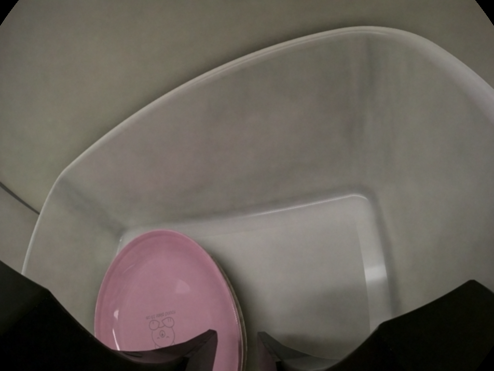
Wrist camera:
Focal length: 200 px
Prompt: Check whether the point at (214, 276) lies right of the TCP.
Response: no

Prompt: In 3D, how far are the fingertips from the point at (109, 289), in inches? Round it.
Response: 7

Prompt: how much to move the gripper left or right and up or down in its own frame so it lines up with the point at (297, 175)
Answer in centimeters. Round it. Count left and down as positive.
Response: -4, -7

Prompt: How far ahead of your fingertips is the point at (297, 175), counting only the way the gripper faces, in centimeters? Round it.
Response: 8

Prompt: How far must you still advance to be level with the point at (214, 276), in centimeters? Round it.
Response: 5

